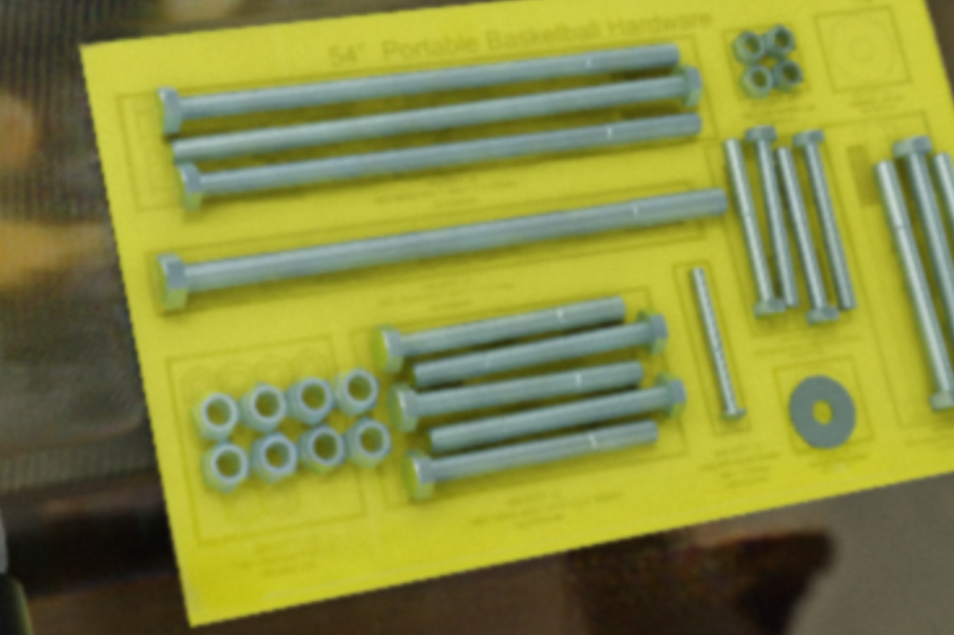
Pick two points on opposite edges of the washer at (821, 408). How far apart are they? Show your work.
Actual span: about 3.1 cm
Opposite edges: (821, 374), (821, 450)
Span in pixels = 450 - 374 = 76 px
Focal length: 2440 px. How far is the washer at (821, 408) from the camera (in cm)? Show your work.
Distance from the camera = focal length * actual span / span in pixels = 2440 * 3.1 / 76 = 99.5 cm
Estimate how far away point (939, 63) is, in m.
1.07
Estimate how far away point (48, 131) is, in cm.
91.9
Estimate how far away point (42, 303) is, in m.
0.90
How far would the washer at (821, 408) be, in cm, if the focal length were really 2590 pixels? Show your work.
Distance from the camera = focal length * actual span / span in pixels = 2590 * 3.1 / 76 = 105.6 cm
